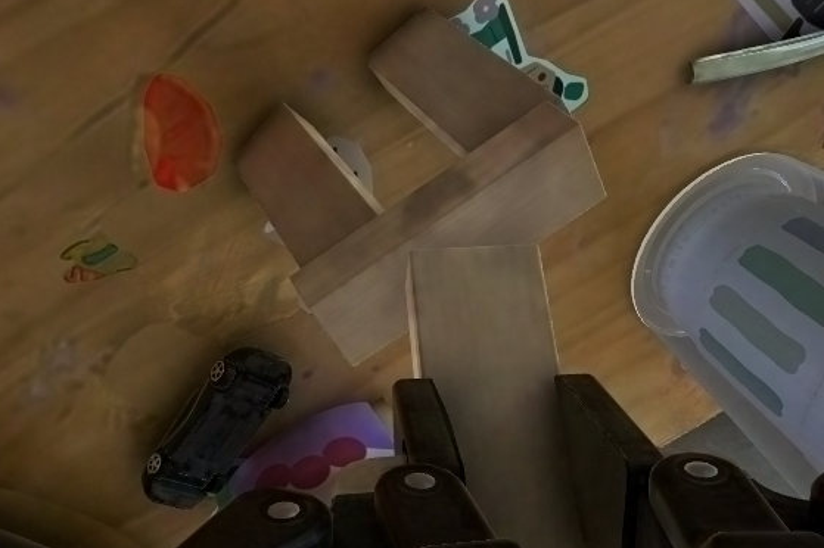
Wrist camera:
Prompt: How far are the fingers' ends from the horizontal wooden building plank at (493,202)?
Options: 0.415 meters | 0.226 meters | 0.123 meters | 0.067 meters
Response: 0.067 meters

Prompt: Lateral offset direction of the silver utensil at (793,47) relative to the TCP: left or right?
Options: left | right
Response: right

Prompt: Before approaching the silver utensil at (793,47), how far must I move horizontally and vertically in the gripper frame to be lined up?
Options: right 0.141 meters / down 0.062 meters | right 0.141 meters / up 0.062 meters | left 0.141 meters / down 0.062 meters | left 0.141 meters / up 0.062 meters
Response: right 0.141 meters / up 0.062 meters

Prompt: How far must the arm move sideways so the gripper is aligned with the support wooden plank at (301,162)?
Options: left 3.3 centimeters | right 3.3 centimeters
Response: left 3.3 centimeters

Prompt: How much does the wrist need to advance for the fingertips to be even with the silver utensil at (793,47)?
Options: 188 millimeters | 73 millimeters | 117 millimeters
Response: 188 millimeters

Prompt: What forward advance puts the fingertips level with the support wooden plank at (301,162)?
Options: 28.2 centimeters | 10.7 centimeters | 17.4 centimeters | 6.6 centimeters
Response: 10.7 centimeters

